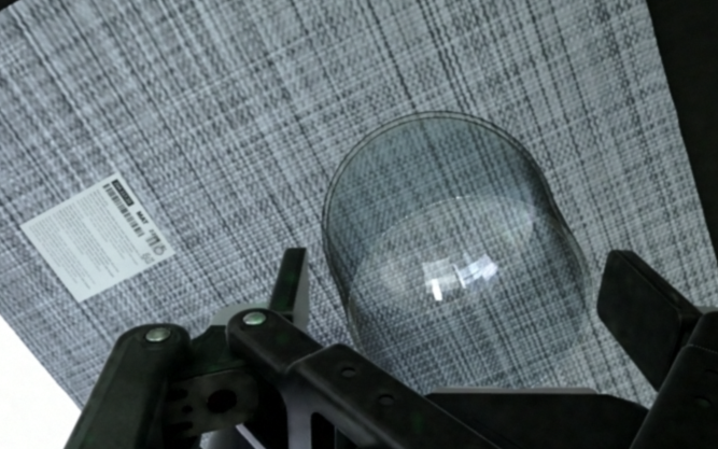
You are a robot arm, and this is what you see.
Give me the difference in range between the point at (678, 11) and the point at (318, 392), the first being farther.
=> roughly 0.146 meters
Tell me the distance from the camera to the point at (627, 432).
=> roughly 0.087 meters
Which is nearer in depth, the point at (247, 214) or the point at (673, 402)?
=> the point at (673, 402)
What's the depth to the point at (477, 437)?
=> roughly 0.076 meters
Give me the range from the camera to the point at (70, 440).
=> roughly 0.081 meters
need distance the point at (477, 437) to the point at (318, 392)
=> roughly 0.026 meters
